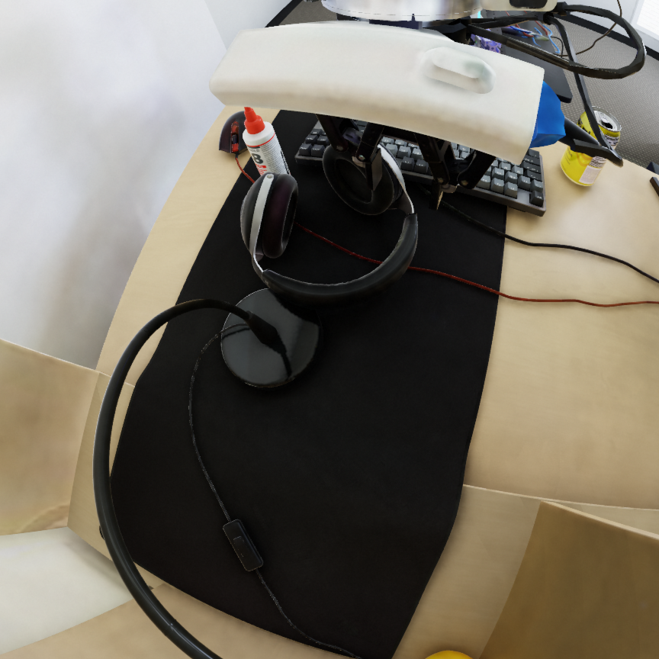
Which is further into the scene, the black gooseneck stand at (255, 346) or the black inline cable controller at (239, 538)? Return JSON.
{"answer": "black gooseneck stand"}
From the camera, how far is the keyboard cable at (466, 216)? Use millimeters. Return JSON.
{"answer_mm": 410}
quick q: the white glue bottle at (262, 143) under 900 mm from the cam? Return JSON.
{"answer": true}
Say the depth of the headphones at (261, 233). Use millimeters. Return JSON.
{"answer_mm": 369}
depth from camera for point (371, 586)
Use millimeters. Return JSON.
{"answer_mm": 283}
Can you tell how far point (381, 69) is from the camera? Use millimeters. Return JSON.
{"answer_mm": 99}
